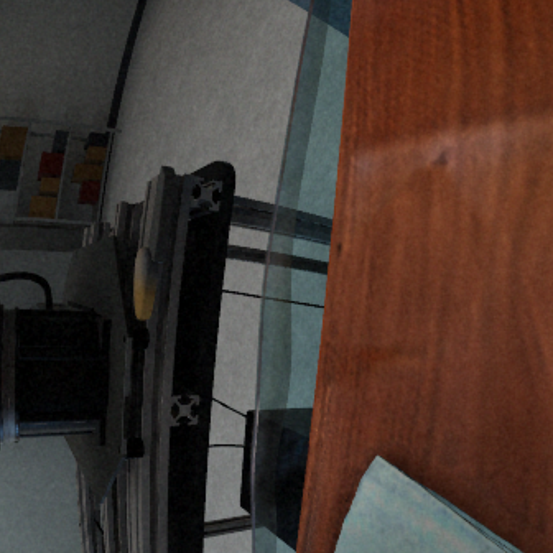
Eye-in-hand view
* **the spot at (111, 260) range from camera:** 30.0 cm
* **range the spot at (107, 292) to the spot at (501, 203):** 25.6 cm
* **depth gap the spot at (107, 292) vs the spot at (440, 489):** 18.3 cm
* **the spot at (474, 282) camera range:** 12.0 cm
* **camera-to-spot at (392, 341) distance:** 14.3 cm
